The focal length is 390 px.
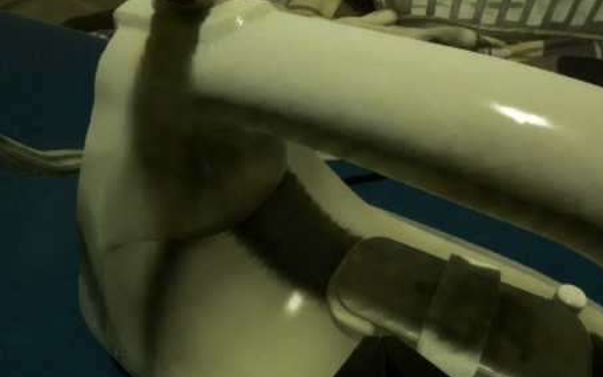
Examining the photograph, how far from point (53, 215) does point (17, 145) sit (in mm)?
151

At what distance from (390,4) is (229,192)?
1.699ft

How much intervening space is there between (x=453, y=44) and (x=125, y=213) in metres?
0.389

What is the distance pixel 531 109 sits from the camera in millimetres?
57

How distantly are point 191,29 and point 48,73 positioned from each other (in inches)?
12.22

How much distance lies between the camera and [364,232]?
142mm

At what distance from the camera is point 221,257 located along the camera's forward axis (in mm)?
116

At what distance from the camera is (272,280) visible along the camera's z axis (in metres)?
0.122

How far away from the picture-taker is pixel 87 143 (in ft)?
0.341

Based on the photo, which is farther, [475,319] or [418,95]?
[475,319]

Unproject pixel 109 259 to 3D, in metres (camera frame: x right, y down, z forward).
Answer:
(-0.049, 0.019, 0.113)

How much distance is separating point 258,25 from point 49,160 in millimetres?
64

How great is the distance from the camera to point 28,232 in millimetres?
215

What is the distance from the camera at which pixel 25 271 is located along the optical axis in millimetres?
197

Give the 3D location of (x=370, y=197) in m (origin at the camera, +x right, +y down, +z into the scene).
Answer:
(0.042, 0.005, 0.226)

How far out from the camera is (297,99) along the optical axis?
0.248ft

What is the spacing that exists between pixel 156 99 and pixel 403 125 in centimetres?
5.5

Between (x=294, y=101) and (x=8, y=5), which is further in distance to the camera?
(x=8, y=5)

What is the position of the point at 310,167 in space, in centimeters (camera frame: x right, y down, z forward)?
(0.5, -0.8, 14.9)

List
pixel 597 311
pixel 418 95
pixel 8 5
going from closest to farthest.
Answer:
pixel 418 95, pixel 597 311, pixel 8 5

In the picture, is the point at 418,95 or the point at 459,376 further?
the point at 459,376

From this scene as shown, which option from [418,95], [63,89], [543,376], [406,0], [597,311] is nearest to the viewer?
[418,95]

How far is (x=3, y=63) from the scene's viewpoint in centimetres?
35.3
